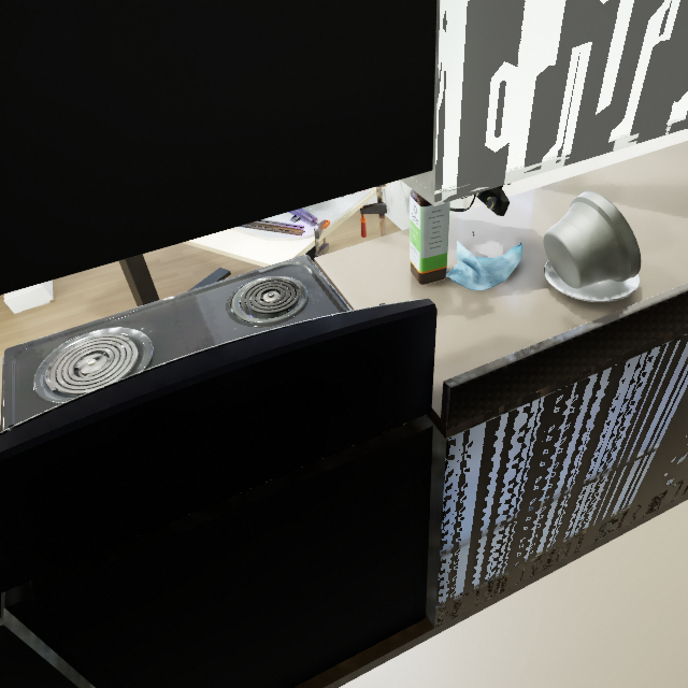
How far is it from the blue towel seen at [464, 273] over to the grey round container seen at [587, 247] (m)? 0.29
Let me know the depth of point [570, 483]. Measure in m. 1.42
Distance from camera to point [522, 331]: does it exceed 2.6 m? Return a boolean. false
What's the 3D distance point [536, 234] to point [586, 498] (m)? 0.73
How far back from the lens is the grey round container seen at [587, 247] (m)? 1.15
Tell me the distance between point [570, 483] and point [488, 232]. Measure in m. 0.69
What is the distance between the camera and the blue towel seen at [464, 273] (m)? 1.35
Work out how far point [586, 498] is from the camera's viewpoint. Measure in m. 1.53
